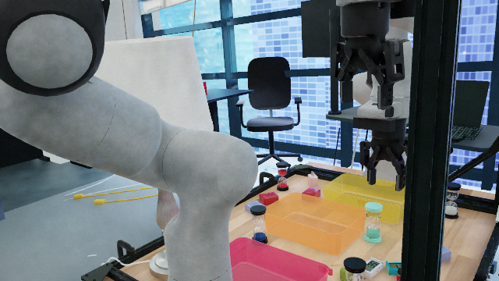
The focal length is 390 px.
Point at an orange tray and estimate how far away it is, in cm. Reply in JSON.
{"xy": [334, 222], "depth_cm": 118.2}
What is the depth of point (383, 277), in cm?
91.4
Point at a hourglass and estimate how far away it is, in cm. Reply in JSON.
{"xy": [259, 210], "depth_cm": 106.5}
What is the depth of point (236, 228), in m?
1.189
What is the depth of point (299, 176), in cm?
159.6
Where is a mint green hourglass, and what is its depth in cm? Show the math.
Position in the image: (375, 217)
Edge pixels: (372, 243), (373, 202)
Apparent size = sqrt((373 - 372)^2 + (243 - 202)^2) = 41 px
Actual size ≈ 11.1 cm
Distance from the camera = focal length * actual size / apparent size = 390 * 11.1 / 41 = 105.6 cm
